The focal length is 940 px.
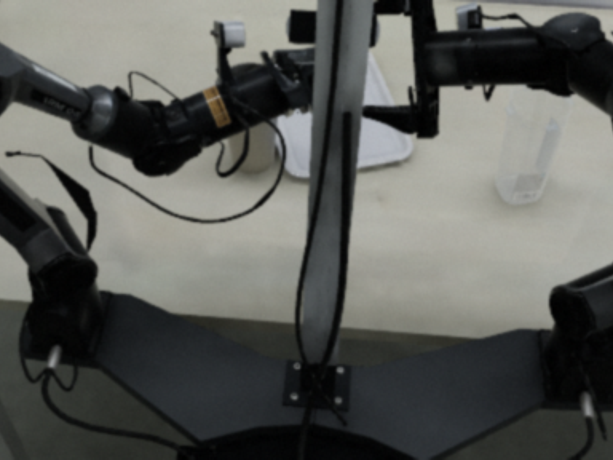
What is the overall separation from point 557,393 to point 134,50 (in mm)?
867

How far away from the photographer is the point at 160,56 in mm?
1513

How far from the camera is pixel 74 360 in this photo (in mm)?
1090

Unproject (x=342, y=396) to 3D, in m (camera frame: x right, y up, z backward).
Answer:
(0.041, -0.190, -1.074)

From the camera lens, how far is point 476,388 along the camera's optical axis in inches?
42.89

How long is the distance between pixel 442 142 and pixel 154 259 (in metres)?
0.460

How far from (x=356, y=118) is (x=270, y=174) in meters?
0.607

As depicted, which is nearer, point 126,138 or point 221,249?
point 126,138

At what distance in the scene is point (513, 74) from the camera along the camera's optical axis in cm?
92.9

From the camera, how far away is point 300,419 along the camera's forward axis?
1057 mm

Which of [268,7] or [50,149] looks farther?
[268,7]

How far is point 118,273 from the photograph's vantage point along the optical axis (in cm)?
123.8

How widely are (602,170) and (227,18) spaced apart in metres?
0.657

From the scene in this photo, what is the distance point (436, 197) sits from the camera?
1324 mm

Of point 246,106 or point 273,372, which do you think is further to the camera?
point 273,372

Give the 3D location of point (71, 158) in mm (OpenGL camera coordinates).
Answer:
(-344, 104, -1369)

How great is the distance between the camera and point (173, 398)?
1.069 meters
